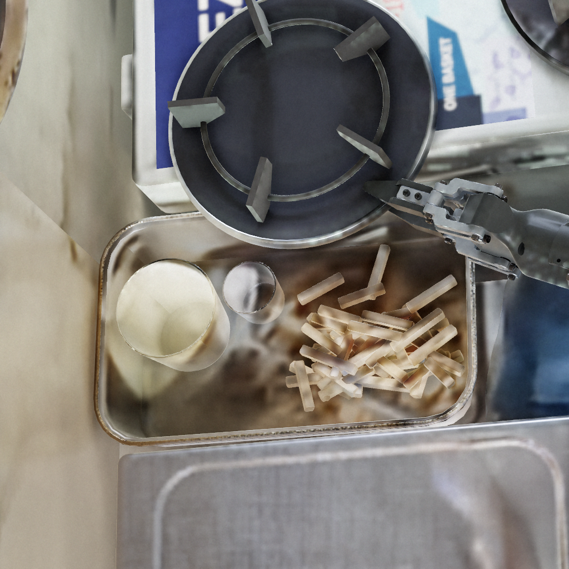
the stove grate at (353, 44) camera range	1.49 meters.
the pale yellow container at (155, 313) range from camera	1.59 meters.
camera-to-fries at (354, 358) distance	1.52 meters.
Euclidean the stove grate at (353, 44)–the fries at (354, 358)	0.23 meters.
